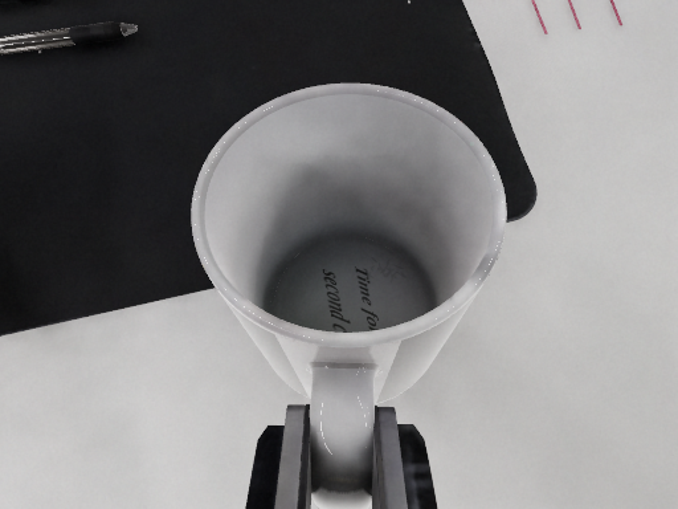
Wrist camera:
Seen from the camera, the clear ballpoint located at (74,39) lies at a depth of 29 centimeters.
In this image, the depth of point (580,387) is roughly 24 centimeters.
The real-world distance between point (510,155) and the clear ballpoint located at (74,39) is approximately 28 centimeters.
